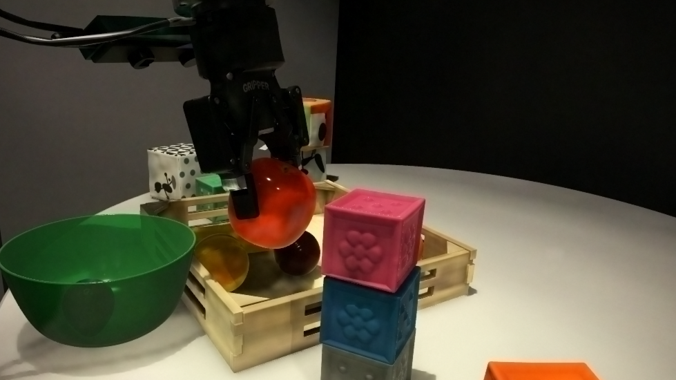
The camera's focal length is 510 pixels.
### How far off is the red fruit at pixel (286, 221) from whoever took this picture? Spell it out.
forty-three centimetres

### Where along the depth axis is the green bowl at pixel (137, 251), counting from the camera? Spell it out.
fifty-one centimetres

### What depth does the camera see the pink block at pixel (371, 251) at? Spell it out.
thirty-three centimetres

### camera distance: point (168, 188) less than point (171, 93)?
yep

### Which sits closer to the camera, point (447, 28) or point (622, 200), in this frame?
point (622, 200)

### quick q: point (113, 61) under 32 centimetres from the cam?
nope

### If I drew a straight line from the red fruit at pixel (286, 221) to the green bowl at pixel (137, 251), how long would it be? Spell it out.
eighteen centimetres

